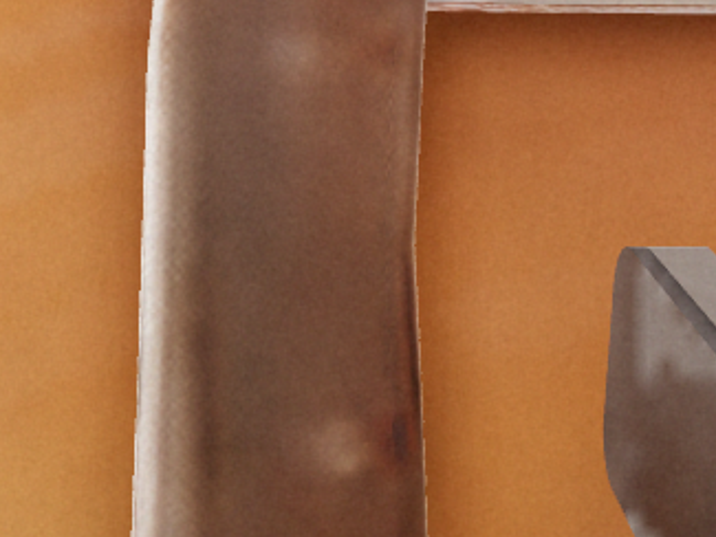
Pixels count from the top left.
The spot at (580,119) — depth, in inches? Somewhere near 7.4 inches.
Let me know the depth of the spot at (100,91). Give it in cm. The depth is 18.5 centimetres.
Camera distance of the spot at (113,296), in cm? I'd say 18.1 centimetres.
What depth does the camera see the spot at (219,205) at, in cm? Maybe 16.1 centimetres.
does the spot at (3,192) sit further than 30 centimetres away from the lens Nope
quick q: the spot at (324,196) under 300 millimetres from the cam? Yep
